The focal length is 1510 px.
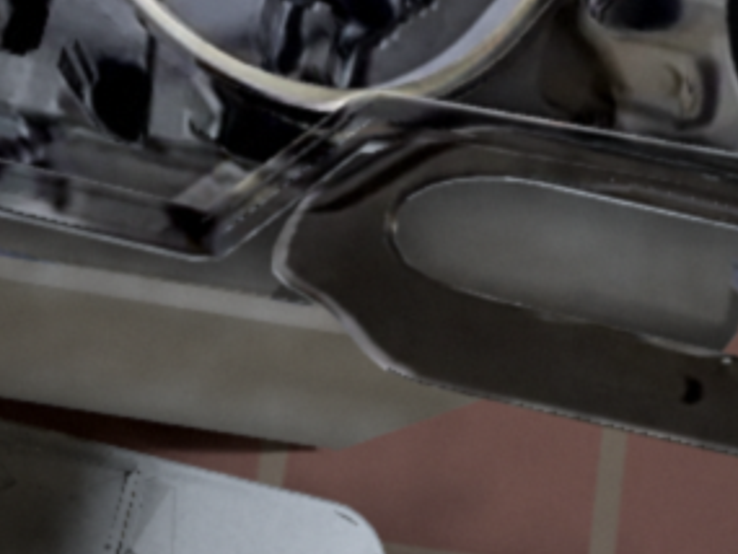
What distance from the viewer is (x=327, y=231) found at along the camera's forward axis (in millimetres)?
390

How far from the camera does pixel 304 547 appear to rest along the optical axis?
107.6 centimetres

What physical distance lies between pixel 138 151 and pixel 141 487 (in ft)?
2.30

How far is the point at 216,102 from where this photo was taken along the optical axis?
1.353 ft

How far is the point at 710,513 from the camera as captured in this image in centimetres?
137.3

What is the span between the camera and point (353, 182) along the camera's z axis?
0.39 meters

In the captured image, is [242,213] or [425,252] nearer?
[242,213]

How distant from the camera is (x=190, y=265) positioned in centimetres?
42.3

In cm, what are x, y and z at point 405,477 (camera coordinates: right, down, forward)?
(3.2, 17.6, 134.1)

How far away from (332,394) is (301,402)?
7.9cm

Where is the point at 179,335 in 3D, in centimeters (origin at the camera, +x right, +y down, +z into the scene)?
(-8.1, 2.5, 64.4)

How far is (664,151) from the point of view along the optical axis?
0.41 m

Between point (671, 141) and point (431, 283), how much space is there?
0.09m

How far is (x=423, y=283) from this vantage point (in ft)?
1.28
